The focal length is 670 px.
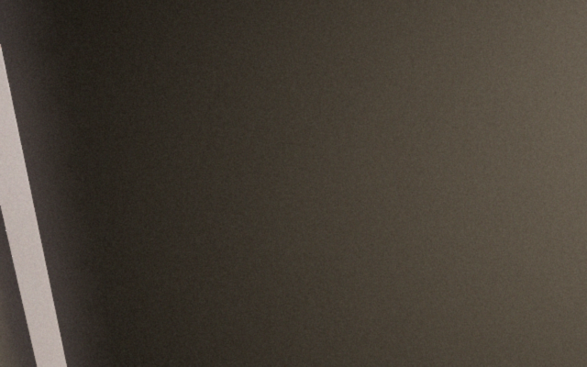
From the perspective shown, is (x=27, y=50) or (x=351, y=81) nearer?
(x=351, y=81)

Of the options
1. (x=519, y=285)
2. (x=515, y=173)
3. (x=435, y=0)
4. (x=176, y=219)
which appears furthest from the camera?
(x=176, y=219)

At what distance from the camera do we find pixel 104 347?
2.30 metres

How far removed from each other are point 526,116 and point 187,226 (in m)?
1.01

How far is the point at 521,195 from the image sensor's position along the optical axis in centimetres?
171.7

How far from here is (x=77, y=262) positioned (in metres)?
2.18

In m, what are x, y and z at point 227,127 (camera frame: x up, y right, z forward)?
(0.155, -0.183, 1.842)

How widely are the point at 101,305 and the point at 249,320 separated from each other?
519 mm

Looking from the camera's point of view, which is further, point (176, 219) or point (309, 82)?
point (176, 219)

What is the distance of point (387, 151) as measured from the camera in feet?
5.76

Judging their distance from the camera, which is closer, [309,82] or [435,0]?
[435,0]

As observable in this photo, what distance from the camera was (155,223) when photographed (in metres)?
2.04

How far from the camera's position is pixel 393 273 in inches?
74.96

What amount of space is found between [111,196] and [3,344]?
0.83 metres

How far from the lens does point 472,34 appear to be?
5.195 ft

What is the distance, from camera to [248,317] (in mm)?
2098

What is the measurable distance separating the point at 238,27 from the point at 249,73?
124 mm

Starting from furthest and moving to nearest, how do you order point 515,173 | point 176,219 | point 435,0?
point 176,219
point 515,173
point 435,0

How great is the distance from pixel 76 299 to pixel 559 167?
1565mm

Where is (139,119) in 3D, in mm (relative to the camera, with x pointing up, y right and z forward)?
(181, -436, 1900)

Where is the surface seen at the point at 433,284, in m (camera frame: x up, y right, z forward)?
(-0.286, 0.394, 1.887)

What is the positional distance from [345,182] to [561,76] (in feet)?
1.98

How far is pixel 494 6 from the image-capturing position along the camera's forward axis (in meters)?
1.55
